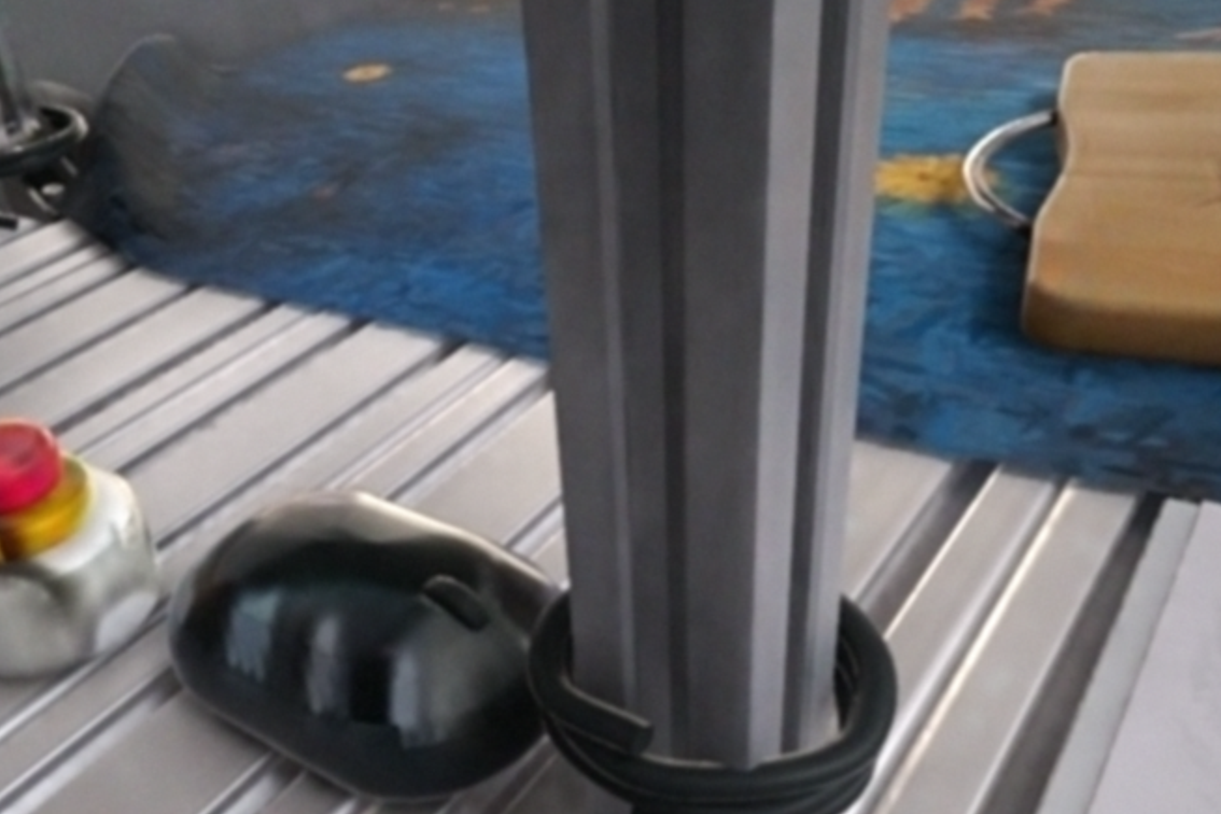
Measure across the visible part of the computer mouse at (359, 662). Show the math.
Physical size ≈ 5.6 cm
Endpoints: (316, 770), (419, 513)
Size in the image = sqrt((419 - 316)^2 + (770 - 513)^2) = 277 px
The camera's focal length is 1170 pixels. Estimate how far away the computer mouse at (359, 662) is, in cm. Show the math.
Distance from the camera = focal length * physical size / size in the image = 1170 * 5.6 / 277 = 23.7 cm
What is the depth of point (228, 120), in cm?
60.5
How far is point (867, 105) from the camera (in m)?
0.132
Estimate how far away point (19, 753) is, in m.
0.246
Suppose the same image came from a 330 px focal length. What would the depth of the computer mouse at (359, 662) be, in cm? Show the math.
Distance from the camera = focal length * physical size / size in the image = 330 * 5.6 / 277 = 6.7 cm
